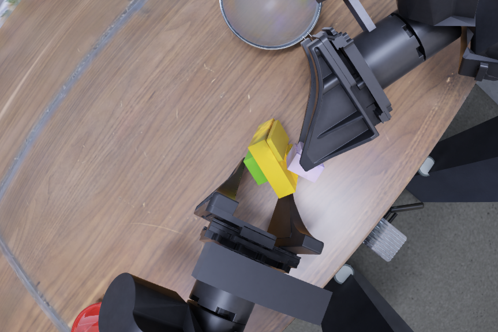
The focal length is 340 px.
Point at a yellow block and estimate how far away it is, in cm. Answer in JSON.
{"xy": [261, 149], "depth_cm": 32.9}
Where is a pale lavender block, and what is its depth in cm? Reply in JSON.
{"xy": [290, 163], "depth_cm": 33.1}
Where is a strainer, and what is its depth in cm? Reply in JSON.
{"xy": [256, 23], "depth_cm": 44.0}
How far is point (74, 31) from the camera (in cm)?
47.3
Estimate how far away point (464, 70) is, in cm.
27.7
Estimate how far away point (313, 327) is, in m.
1.194
